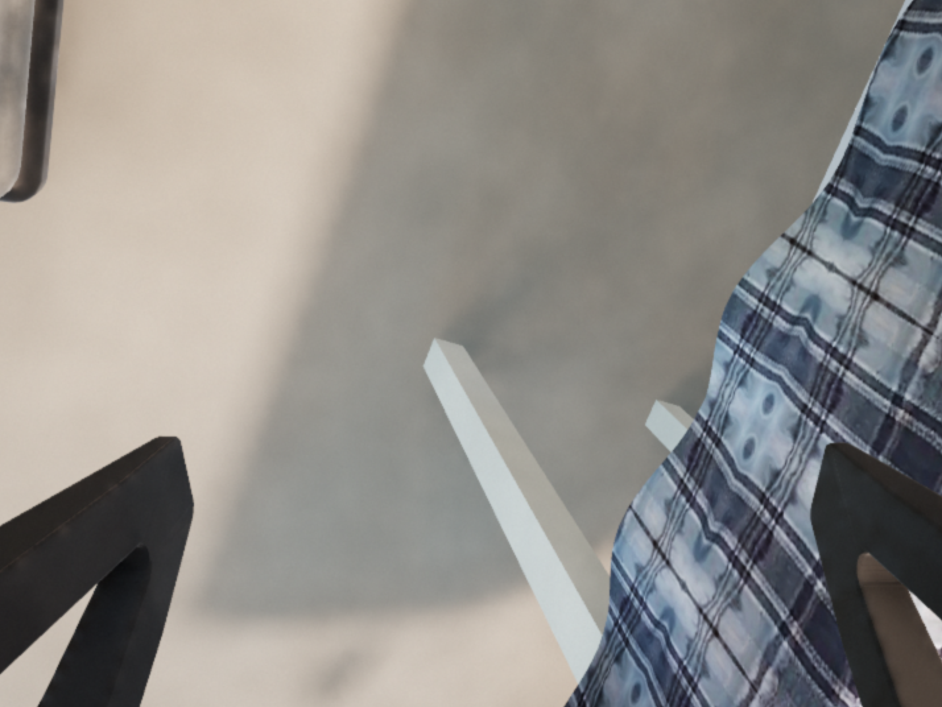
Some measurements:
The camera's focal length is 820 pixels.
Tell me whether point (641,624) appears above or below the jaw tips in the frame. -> Below.
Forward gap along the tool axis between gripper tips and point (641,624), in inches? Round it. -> 8 inches.
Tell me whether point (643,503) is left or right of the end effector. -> Right.
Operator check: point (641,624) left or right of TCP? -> Right.
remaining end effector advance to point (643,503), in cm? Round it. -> 24 centimeters.
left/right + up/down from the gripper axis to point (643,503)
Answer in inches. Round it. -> Right 3 inches, down 9 inches.
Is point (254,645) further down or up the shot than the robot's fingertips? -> Down.
